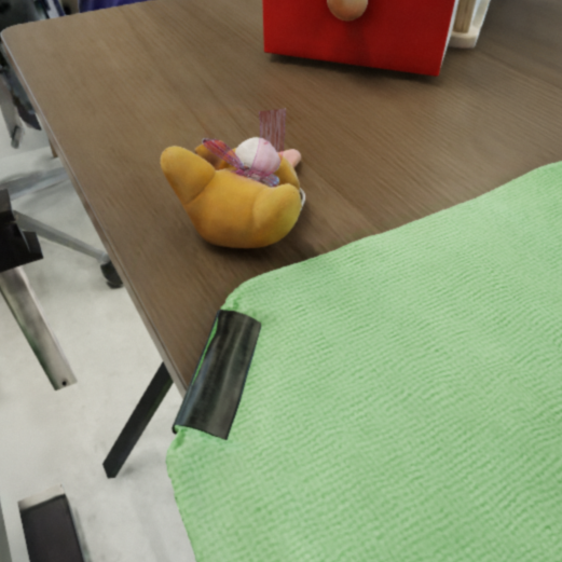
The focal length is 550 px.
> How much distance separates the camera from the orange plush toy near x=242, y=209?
Approx. 0.214 m.
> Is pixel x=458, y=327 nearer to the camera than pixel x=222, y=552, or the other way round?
Pixel x=222, y=552.
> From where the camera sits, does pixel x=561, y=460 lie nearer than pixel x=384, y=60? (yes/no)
Yes.
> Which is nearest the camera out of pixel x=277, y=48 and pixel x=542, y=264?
Pixel x=542, y=264.
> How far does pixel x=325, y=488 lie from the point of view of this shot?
Approx. 0.155 m.
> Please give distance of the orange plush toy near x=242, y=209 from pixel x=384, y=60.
Approx. 0.187 m.
